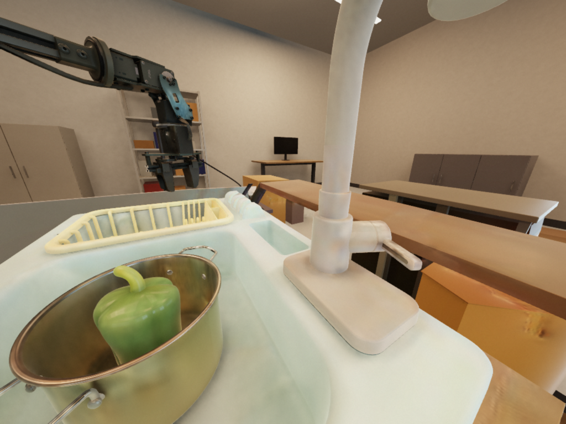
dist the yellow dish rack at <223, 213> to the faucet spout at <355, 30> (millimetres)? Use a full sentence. Going straight from the yellow dish rack at <223, 213> to the faucet spout at <355, 30> covers 248 mm.
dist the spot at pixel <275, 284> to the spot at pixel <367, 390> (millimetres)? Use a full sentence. Going straight from the spot at pixel <275, 284> to the spot at pixel <367, 390> covers 76 mm.
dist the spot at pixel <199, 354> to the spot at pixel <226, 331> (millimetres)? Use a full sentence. Going straight from the spot at pixel <199, 354> to the spot at pixel <226, 331> covers 58 mm.
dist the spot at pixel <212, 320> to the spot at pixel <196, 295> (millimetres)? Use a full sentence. Going straight from the spot at pixel <212, 320> to the spot at pixel <196, 295> covers 63 mm.
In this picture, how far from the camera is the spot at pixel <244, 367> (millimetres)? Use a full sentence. Judging by eye, the spot at pixel <244, 367> is 138 mm from the camera.
